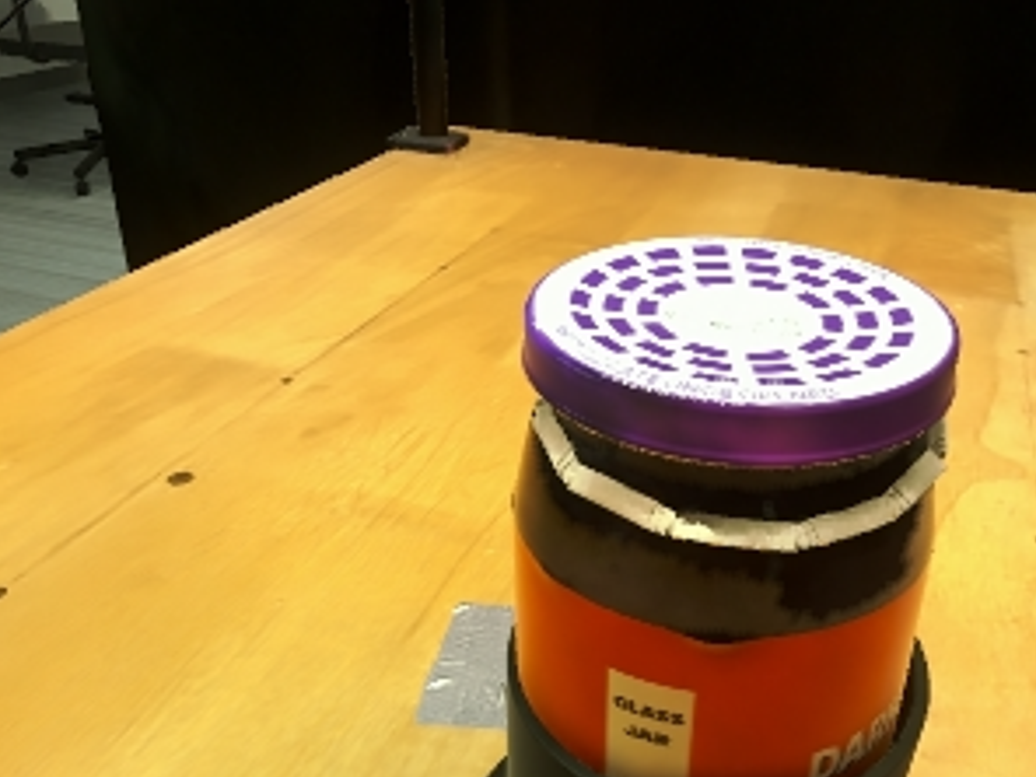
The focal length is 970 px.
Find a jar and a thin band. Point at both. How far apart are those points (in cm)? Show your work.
Jar: pixel (785, 642), depth ≈ 13.7 cm
Thin band: pixel (831, 530), depth ≈ 13.2 cm
Gap in the image plane ≈ 1.7 cm
Depth gap = 13.7 - 13.2 = 0.5 cm
Distance = sqrt(gap in the image plane^2 + depth gap^2) = sqrt(1.7^2 + 0.5^2) = 1.8 cm
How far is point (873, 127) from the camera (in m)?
0.757
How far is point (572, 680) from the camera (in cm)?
15.3
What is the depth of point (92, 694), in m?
0.255
